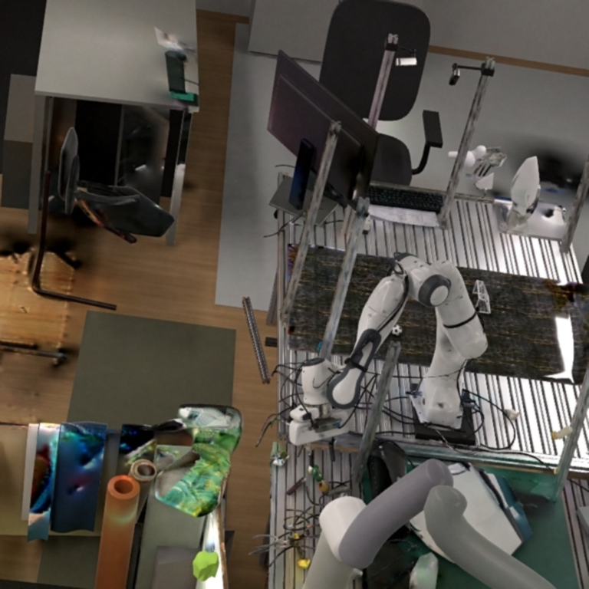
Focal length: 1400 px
Prompt: Camera-to-keyboard near (378, 195) range (meters)? Digits only.
Response: 5.61

Prompt: Checking: how far is the multicoloured cloth near (38, 514) from my camera right now (meters)? Digits only.
Response: 4.73

Prompt: Work out how far the green cloth near (209, 472) is from the camera's viewpoint. (Unit: meters) Digits only.
Response: 4.54

Prompt: Estimate depth: the orange roll near (120, 500). (Unit: meters) Digits only.
Response: 4.40

